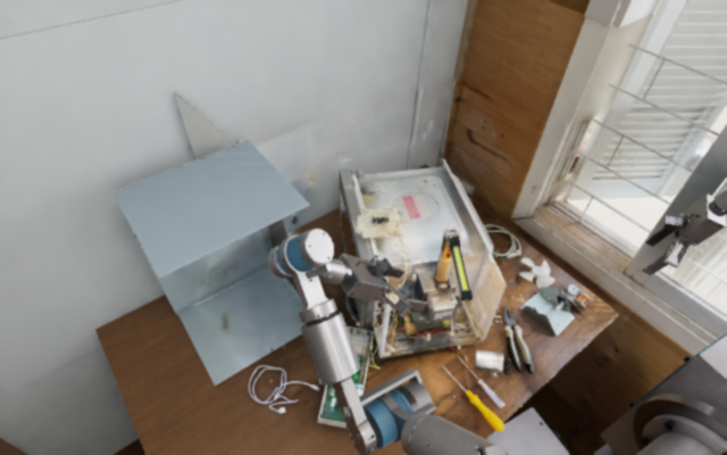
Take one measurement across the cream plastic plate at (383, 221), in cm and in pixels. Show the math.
Real size ~ 11.8 cm
Endpoints: (356, 221), (401, 221)
Size in the image = 401 - 356 = 45 px
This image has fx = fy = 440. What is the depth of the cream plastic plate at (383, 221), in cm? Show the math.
Distance = focal length * real size / size in the image = 440 * 11.8 / 45 = 115.4 cm
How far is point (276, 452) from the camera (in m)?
1.070
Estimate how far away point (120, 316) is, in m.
1.309
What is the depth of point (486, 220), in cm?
163.1
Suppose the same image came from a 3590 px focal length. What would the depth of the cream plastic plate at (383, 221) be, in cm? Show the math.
Distance = focal length * real size / size in the image = 3590 * 11.8 / 45 = 941.4 cm
